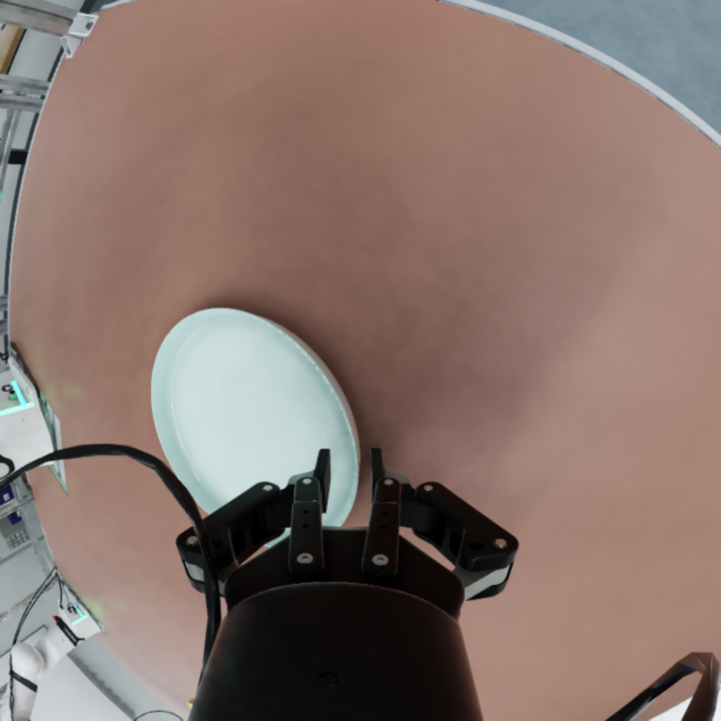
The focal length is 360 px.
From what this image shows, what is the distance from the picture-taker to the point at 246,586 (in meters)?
0.10

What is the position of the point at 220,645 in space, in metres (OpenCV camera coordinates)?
(-0.035, 0.070, 0.065)

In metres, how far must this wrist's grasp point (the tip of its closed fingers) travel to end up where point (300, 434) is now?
0.04

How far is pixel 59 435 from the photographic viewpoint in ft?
1.42

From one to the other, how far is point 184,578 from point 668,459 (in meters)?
0.51

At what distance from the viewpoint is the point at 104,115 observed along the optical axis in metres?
0.25

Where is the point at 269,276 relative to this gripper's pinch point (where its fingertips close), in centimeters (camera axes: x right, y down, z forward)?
(-5.1, -11.4, 0.7)

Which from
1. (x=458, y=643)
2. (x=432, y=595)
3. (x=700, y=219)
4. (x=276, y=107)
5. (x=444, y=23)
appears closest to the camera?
(x=458, y=643)

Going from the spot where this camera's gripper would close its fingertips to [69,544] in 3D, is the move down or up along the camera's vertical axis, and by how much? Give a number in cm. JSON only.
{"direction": "down", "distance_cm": 39.7}

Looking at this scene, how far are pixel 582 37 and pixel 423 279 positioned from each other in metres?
1.08

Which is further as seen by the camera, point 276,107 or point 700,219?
point 276,107

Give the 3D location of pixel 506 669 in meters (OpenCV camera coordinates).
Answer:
(0.134, 0.285, 0.227)

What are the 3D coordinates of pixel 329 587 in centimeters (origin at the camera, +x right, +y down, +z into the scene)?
(-0.8, 5.4, 7.5)

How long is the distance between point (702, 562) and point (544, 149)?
298mm

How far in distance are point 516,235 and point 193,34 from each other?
1.017 ft

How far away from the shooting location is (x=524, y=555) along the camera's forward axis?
0.20 meters

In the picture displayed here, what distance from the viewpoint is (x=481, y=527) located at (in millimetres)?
128

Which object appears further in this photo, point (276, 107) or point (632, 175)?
point (276, 107)

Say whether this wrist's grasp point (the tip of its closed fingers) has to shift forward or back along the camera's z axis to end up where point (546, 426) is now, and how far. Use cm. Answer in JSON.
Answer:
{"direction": "back", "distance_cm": 3.4}

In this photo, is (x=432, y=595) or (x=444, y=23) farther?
(x=444, y=23)

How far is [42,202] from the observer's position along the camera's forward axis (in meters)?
0.33

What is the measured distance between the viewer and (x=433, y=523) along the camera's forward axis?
0.517 feet

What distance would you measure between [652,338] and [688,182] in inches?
3.50

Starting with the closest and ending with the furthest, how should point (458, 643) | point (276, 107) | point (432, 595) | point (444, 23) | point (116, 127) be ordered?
point (458, 643) → point (432, 595) → point (444, 23) → point (276, 107) → point (116, 127)

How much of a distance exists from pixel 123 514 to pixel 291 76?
0.53m

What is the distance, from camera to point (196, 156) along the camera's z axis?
21.8 cm

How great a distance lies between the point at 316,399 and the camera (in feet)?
0.72
